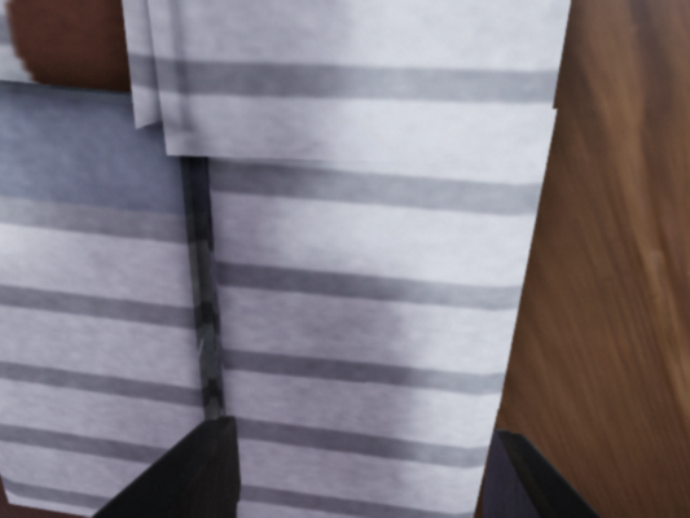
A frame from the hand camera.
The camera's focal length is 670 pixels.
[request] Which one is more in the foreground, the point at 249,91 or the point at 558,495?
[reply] The point at 558,495.
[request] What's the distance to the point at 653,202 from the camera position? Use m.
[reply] 0.159 meters.
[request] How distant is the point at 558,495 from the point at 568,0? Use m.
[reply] 0.094 meters.
